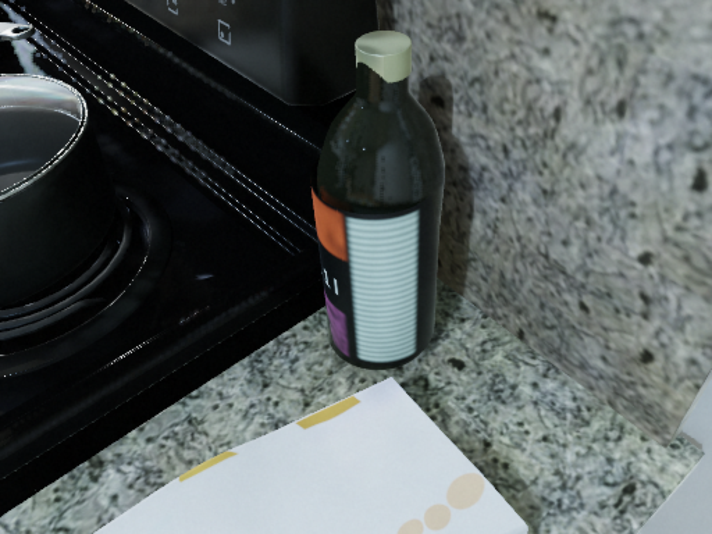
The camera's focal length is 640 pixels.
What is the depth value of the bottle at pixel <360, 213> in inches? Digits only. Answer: 15
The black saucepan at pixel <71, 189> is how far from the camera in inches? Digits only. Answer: 18
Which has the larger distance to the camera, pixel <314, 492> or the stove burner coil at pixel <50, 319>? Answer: stove burner coil at pixel <50, 319>
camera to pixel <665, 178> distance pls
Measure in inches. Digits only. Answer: 13
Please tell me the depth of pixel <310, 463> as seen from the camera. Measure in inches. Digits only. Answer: 15
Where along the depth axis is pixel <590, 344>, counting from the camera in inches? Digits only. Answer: 18
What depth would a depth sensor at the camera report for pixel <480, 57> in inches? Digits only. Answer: 16
